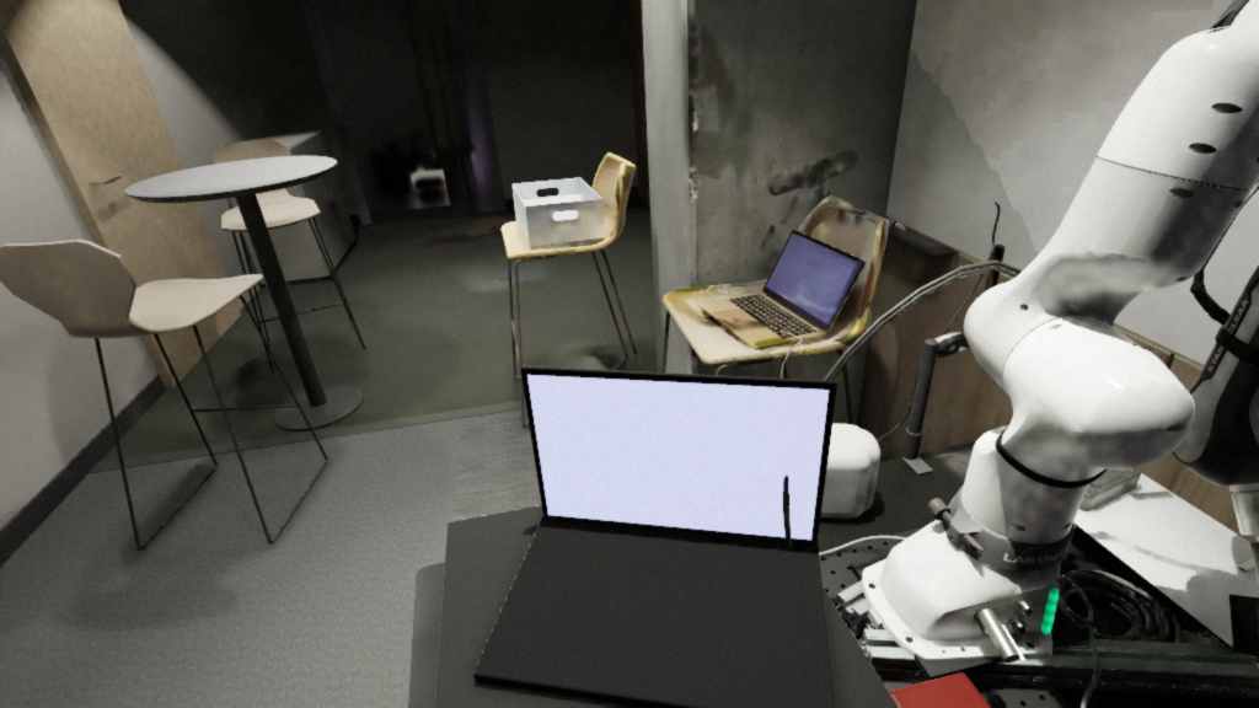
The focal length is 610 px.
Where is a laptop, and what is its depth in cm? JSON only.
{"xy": [647, 507], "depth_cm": 77.6}
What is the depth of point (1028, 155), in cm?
134.6
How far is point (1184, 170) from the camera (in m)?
0.477
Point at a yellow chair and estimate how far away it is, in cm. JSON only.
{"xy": [615, 226], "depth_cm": 225.6}
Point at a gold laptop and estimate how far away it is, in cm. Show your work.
Pixel: (816, 295)
Endpoints: (739, 337), (847, 253)
Size in pixels = sqrt((847 - 739)^2 + (337 - 253)^2) = 137 px
Physical size ≈ 35.0 cm
Distance from the camera = focal length * physical size / size in pixels = 610 * 35.0 / 137 = 155.8 cm
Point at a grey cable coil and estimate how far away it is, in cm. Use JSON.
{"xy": [1099, 583], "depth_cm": 81.0}
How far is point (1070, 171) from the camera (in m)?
1.250
